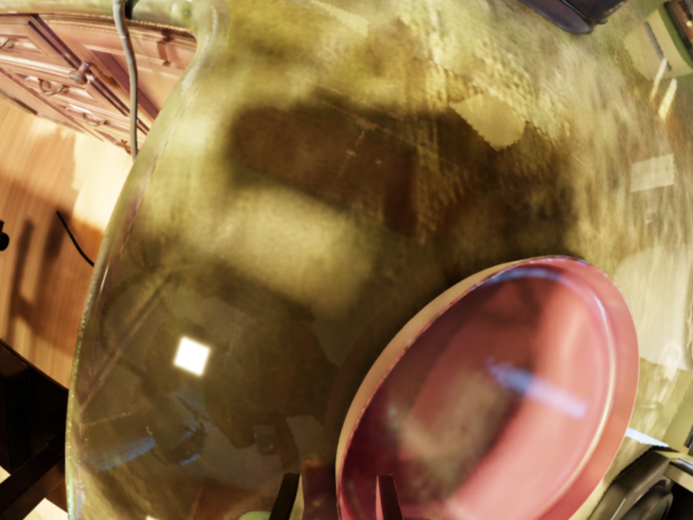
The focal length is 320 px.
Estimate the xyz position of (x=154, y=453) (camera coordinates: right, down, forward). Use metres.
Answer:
(-0.089, 0.089, 0.113)

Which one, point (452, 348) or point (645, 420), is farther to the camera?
point (645, 420)

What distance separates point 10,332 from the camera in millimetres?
818

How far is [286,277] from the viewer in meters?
0.12

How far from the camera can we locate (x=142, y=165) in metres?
0.12

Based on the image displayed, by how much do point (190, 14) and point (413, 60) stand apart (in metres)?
0.12

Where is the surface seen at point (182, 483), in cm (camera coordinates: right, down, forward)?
(-7.8, 10.6, 11.5)

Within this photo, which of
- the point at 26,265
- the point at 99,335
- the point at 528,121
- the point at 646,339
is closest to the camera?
the point at 99,335

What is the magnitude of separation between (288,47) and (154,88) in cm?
29.5

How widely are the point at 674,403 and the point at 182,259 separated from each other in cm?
42.8

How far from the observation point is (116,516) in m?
0.11

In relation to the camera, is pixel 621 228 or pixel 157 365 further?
pixel 621 228

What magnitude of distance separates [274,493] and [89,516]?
0.12m

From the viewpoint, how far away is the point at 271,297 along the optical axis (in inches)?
4.87

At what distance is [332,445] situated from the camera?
127 millimetres

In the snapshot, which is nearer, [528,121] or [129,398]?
[129,398]

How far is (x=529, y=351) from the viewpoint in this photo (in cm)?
14.1

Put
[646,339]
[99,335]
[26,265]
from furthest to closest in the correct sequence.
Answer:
[26,265] → [646,339] → [99,335]

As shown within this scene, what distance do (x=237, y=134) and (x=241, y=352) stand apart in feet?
0.29

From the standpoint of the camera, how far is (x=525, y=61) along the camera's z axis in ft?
0.48

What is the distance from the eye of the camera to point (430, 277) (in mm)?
134

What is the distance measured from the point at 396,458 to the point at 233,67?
19.1 centimetres

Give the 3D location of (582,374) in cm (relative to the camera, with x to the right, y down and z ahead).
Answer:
(14.0, 6.7, 14.9)
